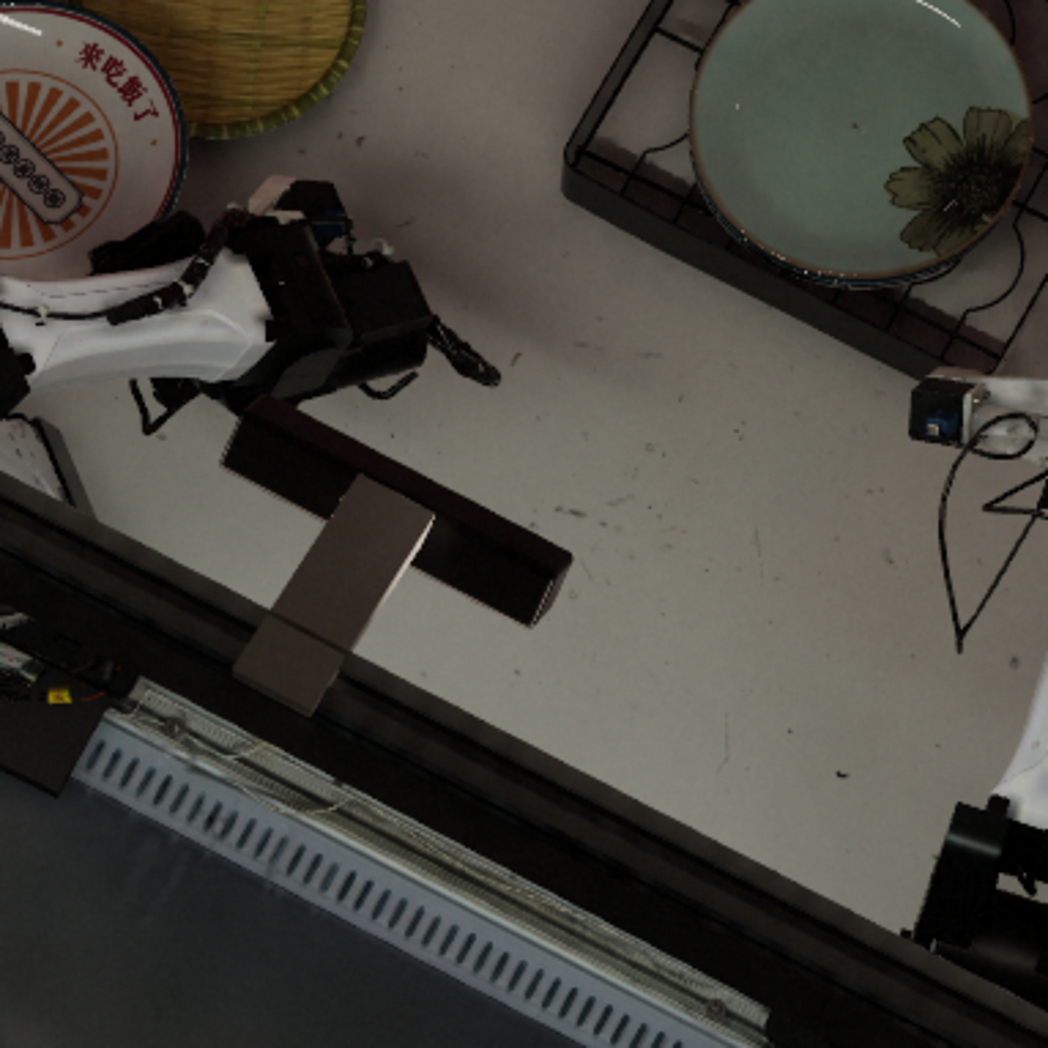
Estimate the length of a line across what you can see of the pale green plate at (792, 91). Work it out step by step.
Physical size ≈ 20.0 cm
Edges: (690, 120), (1034, 120)
Size in the image = 1034 - 690 = 344 px
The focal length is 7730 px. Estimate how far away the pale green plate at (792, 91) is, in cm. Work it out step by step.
Distance = focal length × physical size / size in the image = 7730 × 20.0 / 344 = 449.4 cm
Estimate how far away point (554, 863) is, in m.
3.480
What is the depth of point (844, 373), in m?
4.528
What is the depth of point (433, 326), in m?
4.319
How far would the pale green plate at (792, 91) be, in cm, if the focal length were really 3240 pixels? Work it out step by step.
Distance = focal length × physical size / size in the image = 3240 × 20.0 / 344 = 188.4 cm
